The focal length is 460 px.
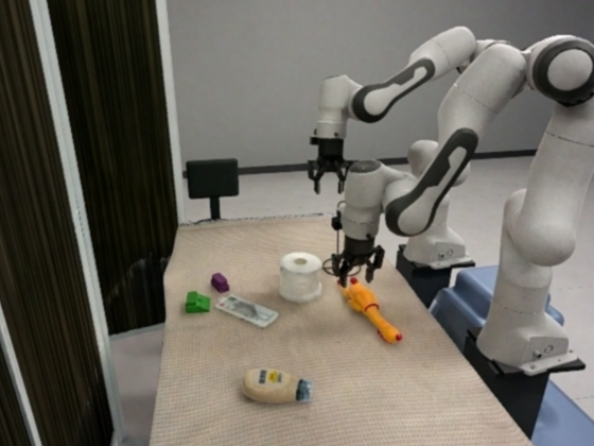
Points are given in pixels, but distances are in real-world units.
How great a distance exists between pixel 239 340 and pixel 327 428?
34.3cm

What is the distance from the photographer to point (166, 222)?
209.0 centimetres

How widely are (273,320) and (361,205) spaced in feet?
1.37

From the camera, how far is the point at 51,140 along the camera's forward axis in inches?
47.45

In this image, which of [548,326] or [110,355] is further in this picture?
[110,355]

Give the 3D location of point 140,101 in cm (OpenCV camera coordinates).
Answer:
(-64.4, -49.9, 185.5)

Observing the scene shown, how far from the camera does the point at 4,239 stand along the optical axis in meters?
0.88

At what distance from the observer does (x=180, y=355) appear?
1104mm

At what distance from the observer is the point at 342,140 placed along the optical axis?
1340 millimetres

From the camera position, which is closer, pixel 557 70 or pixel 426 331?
pixel 557 70

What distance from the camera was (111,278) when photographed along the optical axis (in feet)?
6.80

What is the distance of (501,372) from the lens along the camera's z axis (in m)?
1.06

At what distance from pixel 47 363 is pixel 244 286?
564 millimetres

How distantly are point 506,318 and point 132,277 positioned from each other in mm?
1642

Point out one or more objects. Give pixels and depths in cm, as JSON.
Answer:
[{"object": "orange rubber chicken", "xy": [366, 305], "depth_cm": 124.8}, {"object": "cream mayonnaise bottle", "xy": [279, 392], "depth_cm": 95.0}, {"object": "chair", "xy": [207, 176], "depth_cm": 229.0}, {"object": "green toy block", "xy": [199, 306], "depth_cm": 126.3}, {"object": "white paper towel roll", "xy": [298, 273], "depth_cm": 128.6}]

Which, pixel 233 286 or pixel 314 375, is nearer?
pixel 314 375

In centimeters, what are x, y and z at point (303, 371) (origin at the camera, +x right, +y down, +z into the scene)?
(1.6, 34.4, 106.0)

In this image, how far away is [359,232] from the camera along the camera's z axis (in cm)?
107.1
